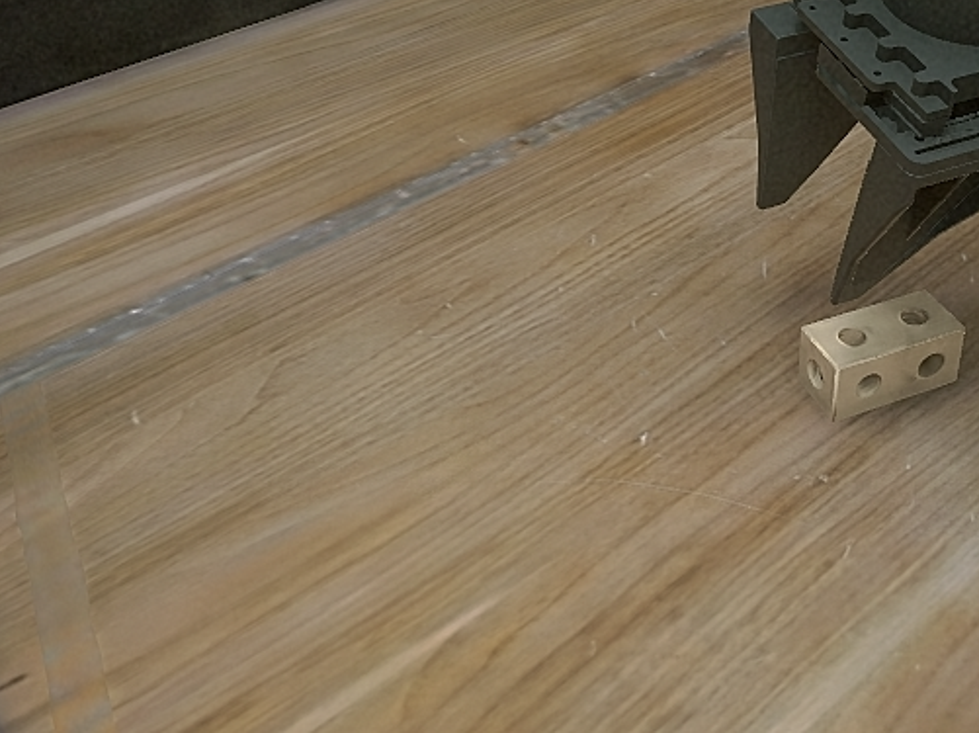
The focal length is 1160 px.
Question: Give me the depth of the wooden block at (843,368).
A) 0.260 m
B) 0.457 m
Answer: B

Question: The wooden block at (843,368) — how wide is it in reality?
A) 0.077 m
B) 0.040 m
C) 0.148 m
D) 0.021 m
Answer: B

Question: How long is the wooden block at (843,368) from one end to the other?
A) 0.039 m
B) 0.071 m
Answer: B

